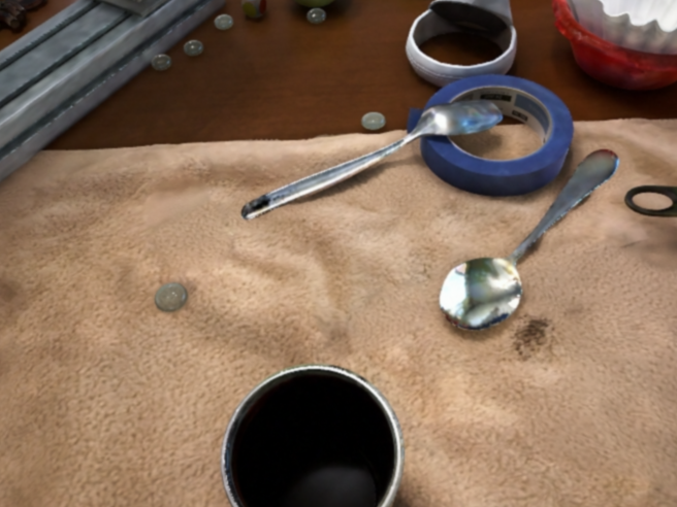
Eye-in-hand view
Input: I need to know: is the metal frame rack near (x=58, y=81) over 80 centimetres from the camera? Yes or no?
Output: no
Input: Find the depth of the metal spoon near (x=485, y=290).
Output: 37.1 centimetres
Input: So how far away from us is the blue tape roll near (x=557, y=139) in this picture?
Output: 41.3 centimetres
